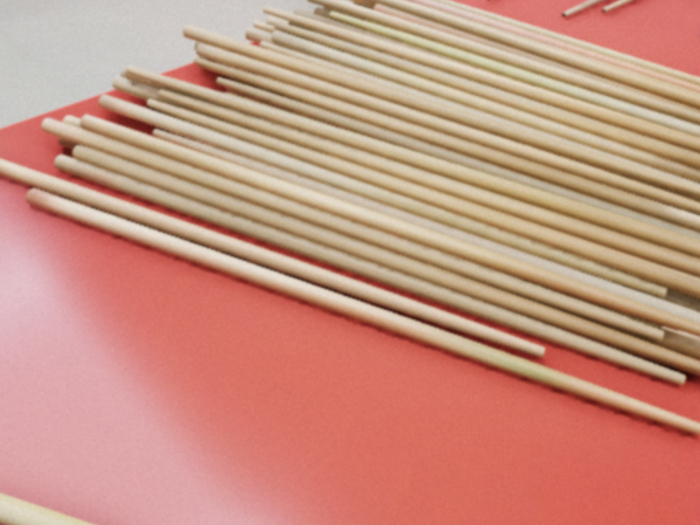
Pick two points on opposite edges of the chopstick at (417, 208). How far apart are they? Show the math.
Actual span ~ 29.5 cm
Edges: (98, 99), (665, 293)
Span in the image = sqrt((665 - 98)**2 + (293 - 99)**2) = 599 px
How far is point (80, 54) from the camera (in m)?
1.90
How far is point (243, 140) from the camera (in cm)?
35.5
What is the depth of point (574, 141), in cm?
37.8
